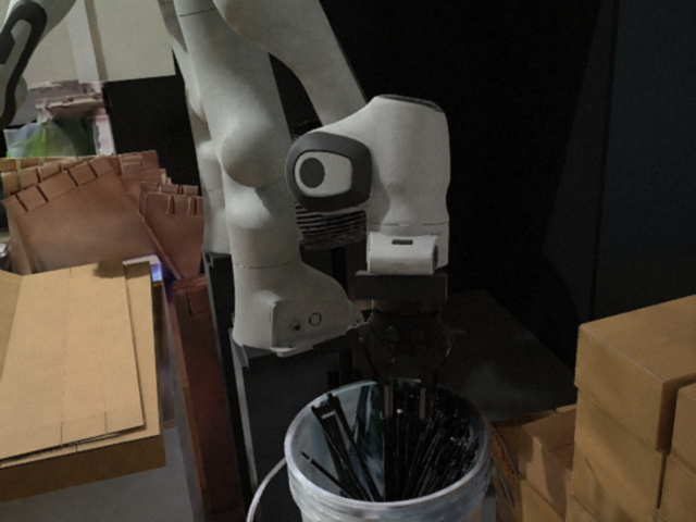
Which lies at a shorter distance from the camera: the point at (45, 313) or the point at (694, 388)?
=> the point at (694, 388)
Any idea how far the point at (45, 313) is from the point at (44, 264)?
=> approximately 0.36m
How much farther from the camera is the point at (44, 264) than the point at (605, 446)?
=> approximately 1.07m
